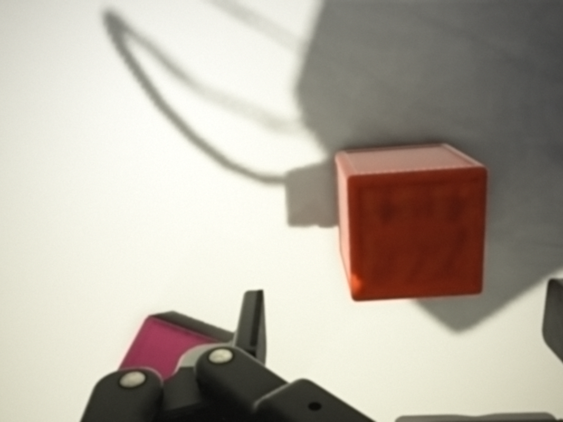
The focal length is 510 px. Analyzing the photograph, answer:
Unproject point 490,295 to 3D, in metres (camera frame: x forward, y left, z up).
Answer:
(0.259, -0.107, -0.043)

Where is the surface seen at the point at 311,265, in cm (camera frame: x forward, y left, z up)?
(25.6, -1.5, -2.7)

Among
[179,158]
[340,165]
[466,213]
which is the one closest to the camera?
[466,213]

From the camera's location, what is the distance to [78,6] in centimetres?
22.2

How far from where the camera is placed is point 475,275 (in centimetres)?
19.9

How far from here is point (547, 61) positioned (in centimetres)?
22.5

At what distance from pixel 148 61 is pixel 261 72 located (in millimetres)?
51

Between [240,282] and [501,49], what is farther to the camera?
[240,282]

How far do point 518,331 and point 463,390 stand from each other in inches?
1.73

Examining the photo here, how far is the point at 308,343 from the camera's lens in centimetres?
26.9

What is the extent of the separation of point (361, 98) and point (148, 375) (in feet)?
0.537

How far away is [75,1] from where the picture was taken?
8.70 inches

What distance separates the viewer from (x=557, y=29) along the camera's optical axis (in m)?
0.221

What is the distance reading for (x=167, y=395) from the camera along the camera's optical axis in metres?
0.110

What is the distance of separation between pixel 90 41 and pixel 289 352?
0.180m

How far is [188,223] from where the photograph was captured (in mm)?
250

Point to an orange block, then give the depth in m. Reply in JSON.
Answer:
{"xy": [388, 209], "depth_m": 0.192}

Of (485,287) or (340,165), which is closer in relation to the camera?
(340,165)
